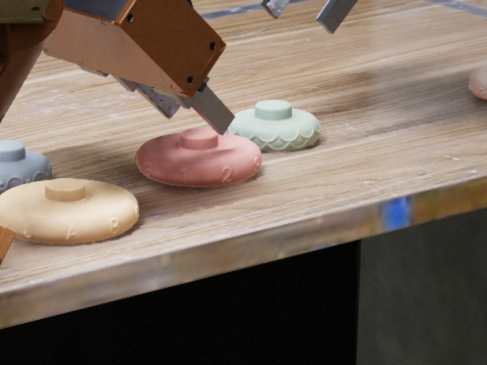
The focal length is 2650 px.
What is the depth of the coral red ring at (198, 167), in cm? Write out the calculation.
Real size: about 8.6 cm
Edges: (135, 157), (261, 157)
Apparent size = 261 - 135 = 126 px
Depth = focal length * real size / apparent size = 2650 * 8.6 / 126 = 180.9 cm
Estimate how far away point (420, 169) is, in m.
1.814
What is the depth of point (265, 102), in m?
1.882
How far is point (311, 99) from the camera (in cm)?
199.1
